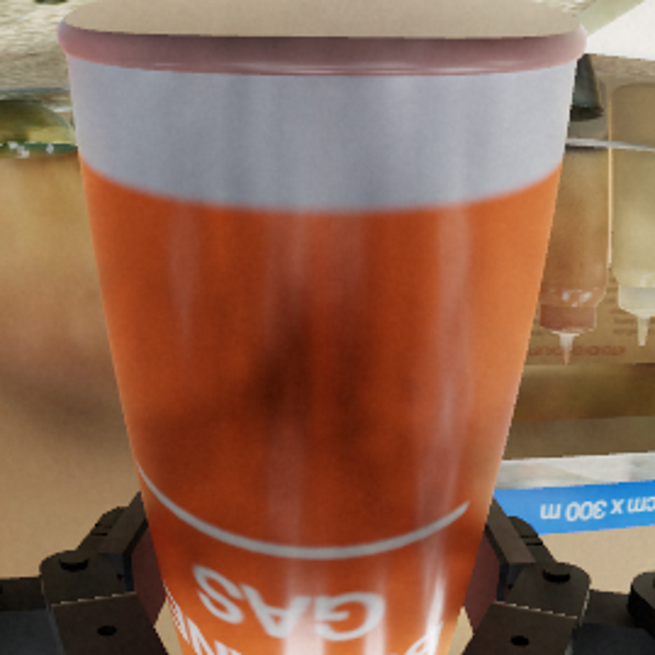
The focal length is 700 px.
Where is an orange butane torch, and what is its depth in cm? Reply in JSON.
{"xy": [237, 256], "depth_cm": 6.7}
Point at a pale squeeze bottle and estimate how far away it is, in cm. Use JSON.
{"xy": [644, 183], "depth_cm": 54.1}
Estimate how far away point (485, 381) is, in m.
0.084
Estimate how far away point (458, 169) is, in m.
0.063
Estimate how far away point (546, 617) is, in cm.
8.5
